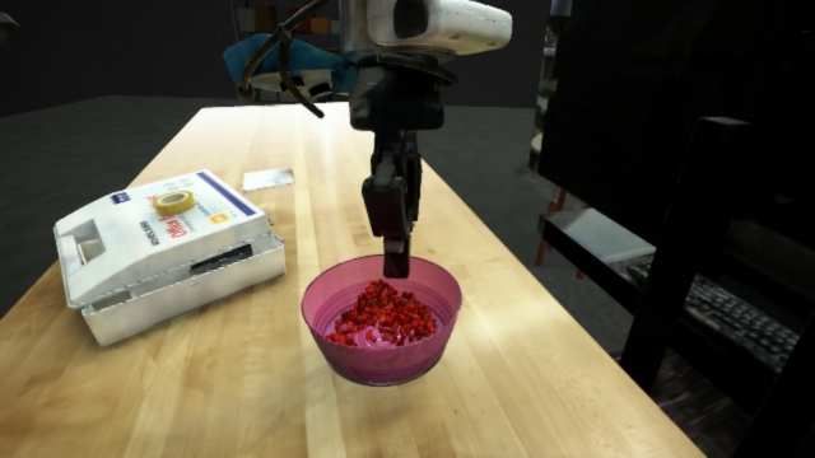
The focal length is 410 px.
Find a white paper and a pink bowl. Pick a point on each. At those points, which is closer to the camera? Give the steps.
White paper: pixel (283, 174), depth ≈ 83.8 cm
Pink bowl: pixel (367, 368), depth ≈ 26.8 cm
Compare the depths: 26.8 < 83.8
Closer: pink bowl
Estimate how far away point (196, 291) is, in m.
0.445
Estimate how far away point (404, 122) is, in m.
0.294
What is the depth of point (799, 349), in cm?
58.3
